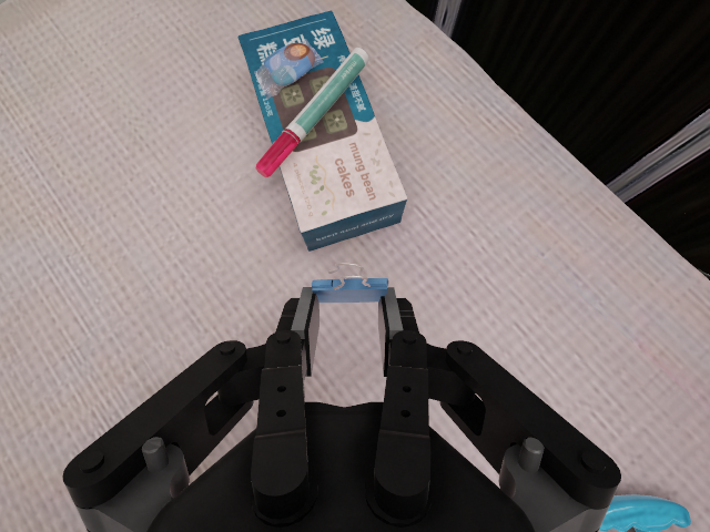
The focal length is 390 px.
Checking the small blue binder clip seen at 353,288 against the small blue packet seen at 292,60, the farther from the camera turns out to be the small blue packet.
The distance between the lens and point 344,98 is 35 centimetres.
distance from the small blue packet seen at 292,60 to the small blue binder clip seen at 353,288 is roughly 27 centimetres
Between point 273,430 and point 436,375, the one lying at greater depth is point 436,375.
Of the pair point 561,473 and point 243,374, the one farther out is point 243,374.
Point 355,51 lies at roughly 34 centimetres from the camera.
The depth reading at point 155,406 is 11 centimetres.
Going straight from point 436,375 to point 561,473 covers 5 centimetres.
